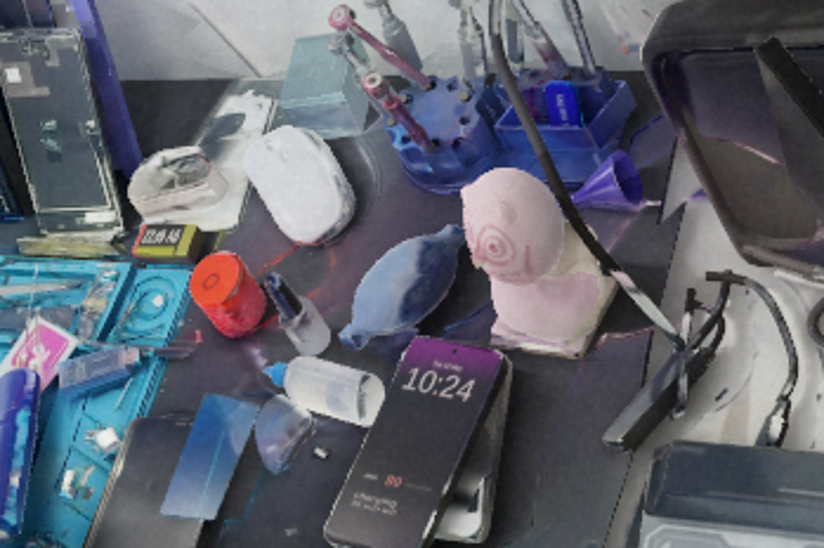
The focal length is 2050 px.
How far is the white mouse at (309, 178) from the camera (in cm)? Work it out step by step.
Actual span ≈ 5.7 cm
Edges: (266, 205), (337, 162)
Span in pixels = sqrt((337 - 266)^2 + (205 - 162)^2) = 83 px
Depth = focal length * actual span / span in pixels = 2050 * 5.7 / 83 = 140.8 cm
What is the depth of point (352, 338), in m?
1.310
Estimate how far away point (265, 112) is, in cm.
150.0
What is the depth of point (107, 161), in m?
1.456
